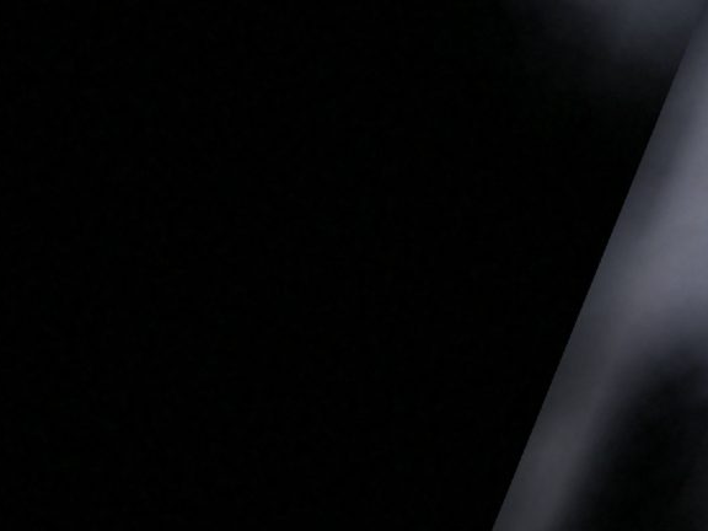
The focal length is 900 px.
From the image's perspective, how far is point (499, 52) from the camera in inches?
95.91

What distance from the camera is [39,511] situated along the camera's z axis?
2268 mm

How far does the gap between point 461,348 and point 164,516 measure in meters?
1.008

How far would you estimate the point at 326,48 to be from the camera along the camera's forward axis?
2166mm

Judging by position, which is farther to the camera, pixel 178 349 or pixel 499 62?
pixel 499 62

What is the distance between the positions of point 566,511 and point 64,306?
7.262 ft

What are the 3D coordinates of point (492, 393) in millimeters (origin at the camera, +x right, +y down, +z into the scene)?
(458, 426, 2980)

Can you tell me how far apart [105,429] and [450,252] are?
41.92 inches

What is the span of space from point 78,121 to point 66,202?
0.595ft

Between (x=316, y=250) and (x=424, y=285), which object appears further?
(x=424, y=285)

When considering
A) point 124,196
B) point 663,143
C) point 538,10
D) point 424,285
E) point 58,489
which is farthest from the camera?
point 663,143

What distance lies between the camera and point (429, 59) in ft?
7.642

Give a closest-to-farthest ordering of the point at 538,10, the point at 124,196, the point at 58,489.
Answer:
the point at 124,196
the point at 58,489
the point at 538,10

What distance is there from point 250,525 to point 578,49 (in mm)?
1673

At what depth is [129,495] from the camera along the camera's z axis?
7.836 ft

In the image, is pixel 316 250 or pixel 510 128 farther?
pixel 510 128

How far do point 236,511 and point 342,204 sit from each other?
94.5cm

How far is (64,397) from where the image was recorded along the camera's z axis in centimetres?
217.8

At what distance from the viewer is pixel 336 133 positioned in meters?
2.273

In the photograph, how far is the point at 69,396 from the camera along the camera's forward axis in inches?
85.96

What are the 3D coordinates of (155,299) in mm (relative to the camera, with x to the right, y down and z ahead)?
(-476, 81, 2198)

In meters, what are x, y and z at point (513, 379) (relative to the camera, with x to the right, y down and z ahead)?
(0.532, 0.380, 3.006)

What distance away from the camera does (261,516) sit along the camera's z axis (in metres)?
2.660
